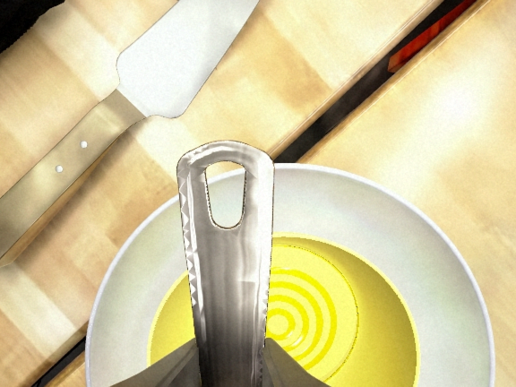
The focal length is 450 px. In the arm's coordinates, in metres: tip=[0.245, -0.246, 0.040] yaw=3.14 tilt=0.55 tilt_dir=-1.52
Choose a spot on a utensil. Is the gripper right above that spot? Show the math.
Utensil: pixel (169, 74)
Going straight down, the gripper lands at: (249, 262)
Gap right in the picture ~ -0.048 m
Gap up in the picture ~ 0.103 m
Picture right, in the arm's axes = (cos(yaw), sin(yaw)) = (cos(3.14), sin(3.14)) = (-1.000, 0.002)
Picture up, in the arm's axes = (-sin(yaw), cos(yaw)) = (-0.002, -1.000)
Move = gap right * picture right + gap up * picture up = -0.048 * (-1.000, 0.002) + 0.103 * (-0.002, -1.000) = (0.048, -0.103) m
Target = tip + move = (0.245, -0.246) + (0.048, -0.103) = (0.293, -0.349) m
Distance to move = sqrt(0.048**2 + (-0.103)**2) = 0.114 m
Lined up (within 0.02 m)? 0.114 >= 0.02, so no
